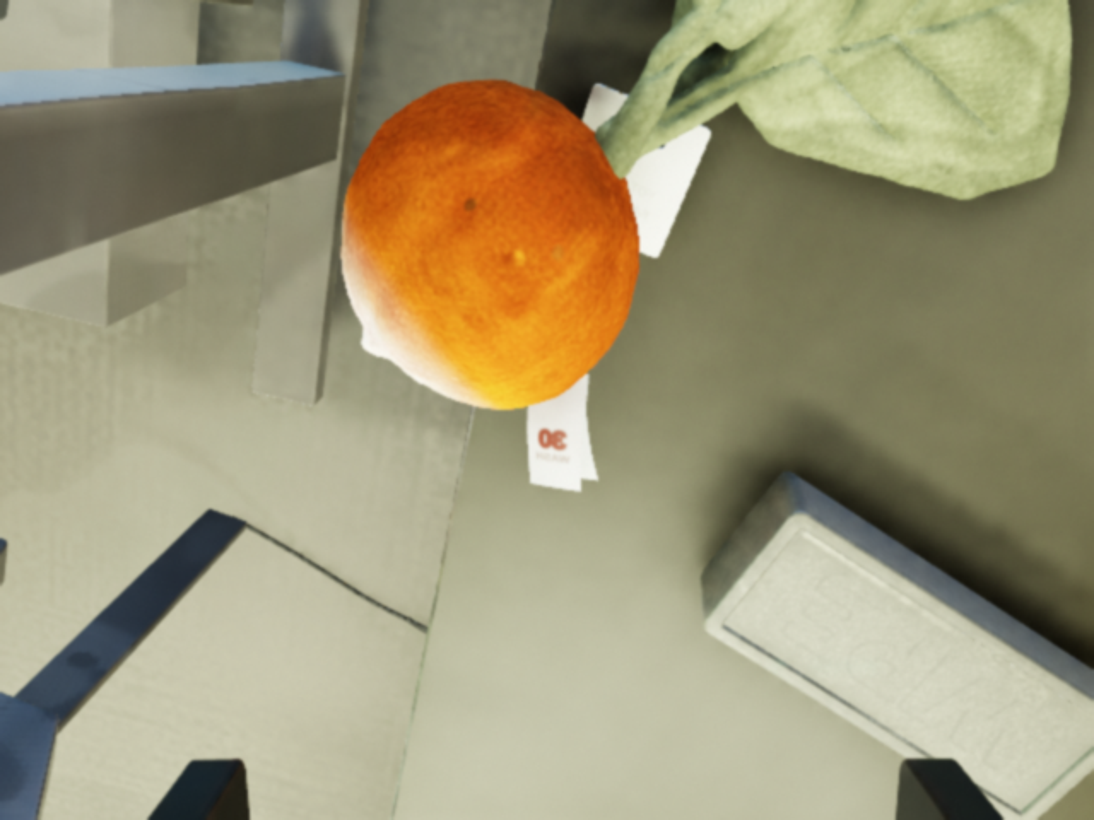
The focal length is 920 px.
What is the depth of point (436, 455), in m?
1.12
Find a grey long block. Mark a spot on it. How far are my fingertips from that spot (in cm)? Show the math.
Where the fingertips would meet: at (570, 764), depth ≈ 13.4 cm
Grey long block: at (829, 617), depth ≈ 27.3 cm
Forward = object depth - fingertip depth = 27.3 - 13.4 = 13.9 cm
Right of the fingertips ≈ 8.0 cm
Down from the fingertips ≈ 1.0 cm
Distance = √(forward² + right² + down²) = √(13.9² + 8.0² + 1.0²) = 16.1 cm
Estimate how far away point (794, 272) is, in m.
0.27
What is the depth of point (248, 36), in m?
0.97
